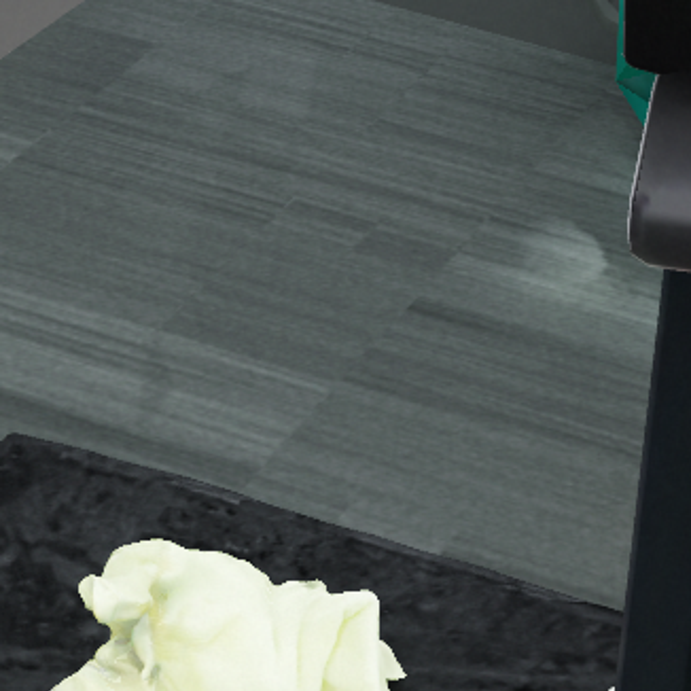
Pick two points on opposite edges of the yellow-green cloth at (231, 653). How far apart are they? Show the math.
Physical span ≈ 14.6 cm
Endpoints: (84, 664), (381, 642)
Apparent span = √((381 − 84)² + (664 − 642)²) = 298 px
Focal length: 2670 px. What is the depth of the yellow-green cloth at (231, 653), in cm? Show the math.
Distance from the camera = focal length × physical span ÷ apparent span = 2670 × 14.6 ÷ 298 = 130.8 cm
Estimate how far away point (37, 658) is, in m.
1.372
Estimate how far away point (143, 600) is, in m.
1.255
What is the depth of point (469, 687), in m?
1.376
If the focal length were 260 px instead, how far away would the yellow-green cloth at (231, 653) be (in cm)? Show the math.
Distance from the camera = focal length × physical span ÷ apparent span = 260 × 14.6 ÷ 298 = 12.7 cm
